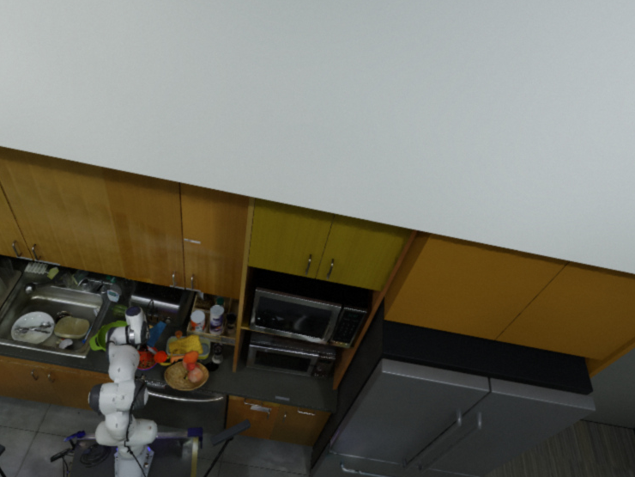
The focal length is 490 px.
the cabinet door @ (299, 431) depth:
3.09 meters
the wicker basket @ (177, 381) depth:
2.65 meters
the yellow cloth @ (190, 343) depth:
2.73 meters
the surface at (24, 298) depth:
2.90 meters
the surface at (488, 322) depth:
1.92 meters
